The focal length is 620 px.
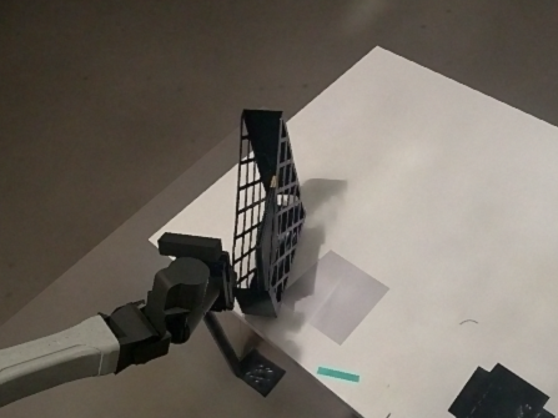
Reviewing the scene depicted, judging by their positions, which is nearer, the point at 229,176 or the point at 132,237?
the point at 229,176

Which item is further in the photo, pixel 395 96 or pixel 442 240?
pixel 395 96

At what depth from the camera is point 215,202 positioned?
1382mm

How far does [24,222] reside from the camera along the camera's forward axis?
2498 mm

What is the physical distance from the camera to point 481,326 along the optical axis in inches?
43.02

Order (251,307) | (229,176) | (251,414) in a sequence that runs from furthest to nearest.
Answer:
(251,414), (229,176), (251,307)

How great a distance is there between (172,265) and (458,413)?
0.529 metres

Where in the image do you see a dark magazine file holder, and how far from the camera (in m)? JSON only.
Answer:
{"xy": [269, 137], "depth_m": 1.147}

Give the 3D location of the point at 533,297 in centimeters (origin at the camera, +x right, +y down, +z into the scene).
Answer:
(46.6, 16.2, 110.6)

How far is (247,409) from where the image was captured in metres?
1.872

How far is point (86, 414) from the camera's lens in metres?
1.961

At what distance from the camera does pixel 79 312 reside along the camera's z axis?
219.6cm

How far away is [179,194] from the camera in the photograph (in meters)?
2.447

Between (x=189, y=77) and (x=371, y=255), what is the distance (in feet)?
6.155

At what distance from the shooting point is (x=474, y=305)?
1120mm

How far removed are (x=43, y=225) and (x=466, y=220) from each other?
1.778 meters

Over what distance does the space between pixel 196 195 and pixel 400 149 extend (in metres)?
1.201

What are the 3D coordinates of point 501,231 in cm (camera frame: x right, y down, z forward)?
(44.1, 4.5, 120.3)
